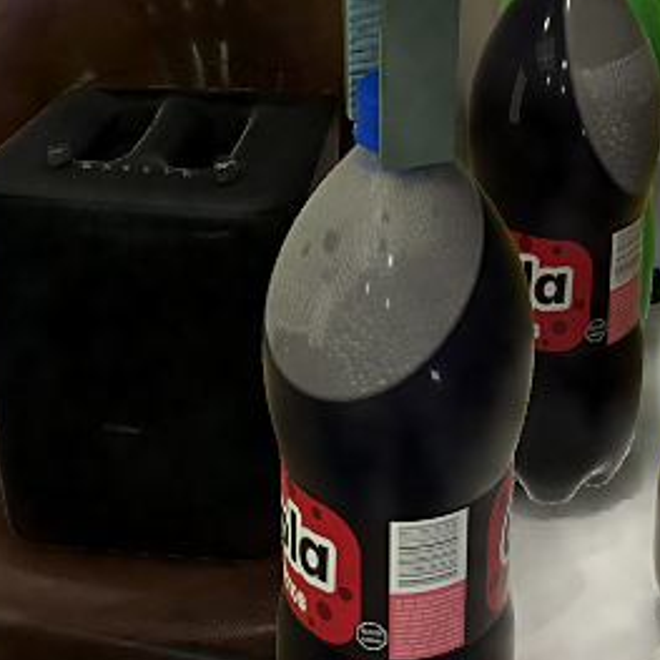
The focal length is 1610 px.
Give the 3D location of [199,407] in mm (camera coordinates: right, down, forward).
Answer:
(-100, 59, 1260)

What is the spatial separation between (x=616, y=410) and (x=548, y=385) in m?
0.046

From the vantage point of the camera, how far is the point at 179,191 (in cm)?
120.7

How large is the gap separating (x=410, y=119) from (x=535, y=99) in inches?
10.22

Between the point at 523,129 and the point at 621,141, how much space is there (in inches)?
1.88

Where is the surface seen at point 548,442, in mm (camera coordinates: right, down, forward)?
(117, 60, 864)

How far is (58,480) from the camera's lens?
132.3cm

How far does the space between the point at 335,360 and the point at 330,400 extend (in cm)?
1.6

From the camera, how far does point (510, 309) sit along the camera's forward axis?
0.551 m

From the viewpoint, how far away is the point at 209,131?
4.416 feet

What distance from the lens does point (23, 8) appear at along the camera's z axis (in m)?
1.413

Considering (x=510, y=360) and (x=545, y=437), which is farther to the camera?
(x=545, y=437)

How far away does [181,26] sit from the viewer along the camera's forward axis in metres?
1.433

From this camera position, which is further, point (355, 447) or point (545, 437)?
point (545, 437)

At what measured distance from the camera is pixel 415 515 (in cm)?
57.8

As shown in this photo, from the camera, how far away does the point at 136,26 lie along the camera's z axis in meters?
1.436

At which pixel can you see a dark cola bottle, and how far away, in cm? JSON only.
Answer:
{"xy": [397, 264], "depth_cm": 53.0}

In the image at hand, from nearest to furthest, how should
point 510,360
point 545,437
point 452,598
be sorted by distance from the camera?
point 510,360 → point 452,598 → point 545,437
